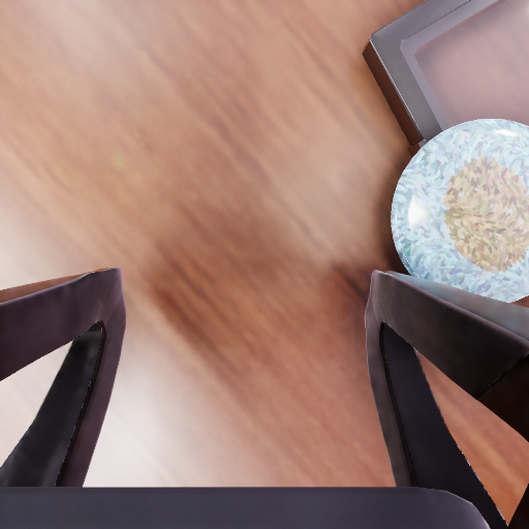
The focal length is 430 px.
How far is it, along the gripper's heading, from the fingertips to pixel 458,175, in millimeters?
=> 9 mm
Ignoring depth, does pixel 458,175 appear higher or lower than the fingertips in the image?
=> higher
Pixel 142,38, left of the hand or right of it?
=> left
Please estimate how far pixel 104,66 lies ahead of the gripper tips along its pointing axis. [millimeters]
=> 34 mm
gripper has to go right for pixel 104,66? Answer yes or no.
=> no
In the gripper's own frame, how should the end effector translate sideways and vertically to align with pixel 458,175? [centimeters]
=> 5 cm right and 3 cm up
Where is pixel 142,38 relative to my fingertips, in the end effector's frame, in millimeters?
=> 26 mm left, 53 mm up and 36 mm forward
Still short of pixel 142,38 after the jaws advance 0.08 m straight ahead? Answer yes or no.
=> no
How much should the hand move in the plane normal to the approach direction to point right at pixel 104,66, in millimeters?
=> 36 mm left and 47 mm up
